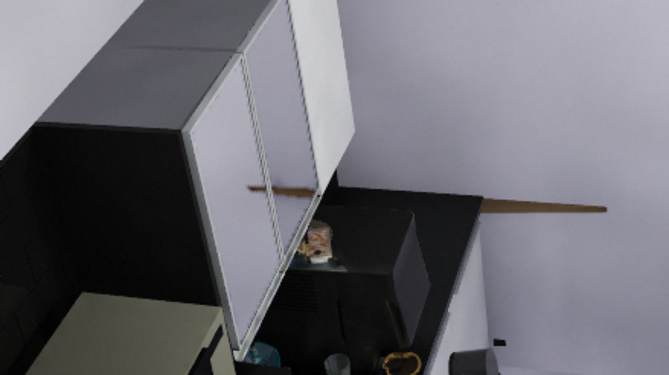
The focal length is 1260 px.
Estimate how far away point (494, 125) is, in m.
4.496
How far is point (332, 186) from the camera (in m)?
4.766
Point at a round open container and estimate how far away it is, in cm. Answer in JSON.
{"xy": [407, 363], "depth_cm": 384.6}
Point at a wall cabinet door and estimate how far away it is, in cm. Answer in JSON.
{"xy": [241, 177], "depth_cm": 297.9}
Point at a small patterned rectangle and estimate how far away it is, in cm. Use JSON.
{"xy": [320, 240], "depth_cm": 383.0}
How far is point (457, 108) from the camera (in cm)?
449.6
